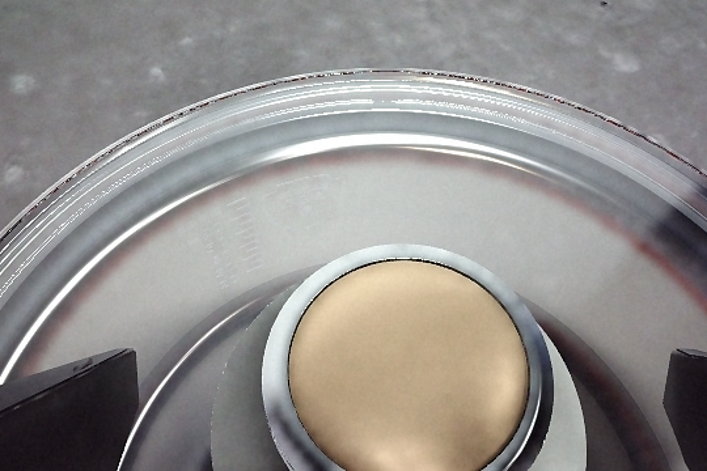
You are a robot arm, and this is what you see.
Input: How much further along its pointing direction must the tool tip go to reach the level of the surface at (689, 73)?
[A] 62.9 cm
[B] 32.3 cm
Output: B
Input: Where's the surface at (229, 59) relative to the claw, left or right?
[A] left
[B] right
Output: A
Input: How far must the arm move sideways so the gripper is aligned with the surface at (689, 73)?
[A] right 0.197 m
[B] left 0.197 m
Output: A
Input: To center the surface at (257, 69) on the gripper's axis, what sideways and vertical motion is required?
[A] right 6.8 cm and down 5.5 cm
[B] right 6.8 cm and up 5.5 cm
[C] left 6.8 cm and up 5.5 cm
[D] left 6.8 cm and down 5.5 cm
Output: C
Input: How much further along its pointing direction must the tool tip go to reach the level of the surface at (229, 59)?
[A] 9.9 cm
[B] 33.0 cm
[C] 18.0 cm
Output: B
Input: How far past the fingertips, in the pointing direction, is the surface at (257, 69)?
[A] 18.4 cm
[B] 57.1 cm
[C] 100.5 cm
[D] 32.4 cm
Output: D
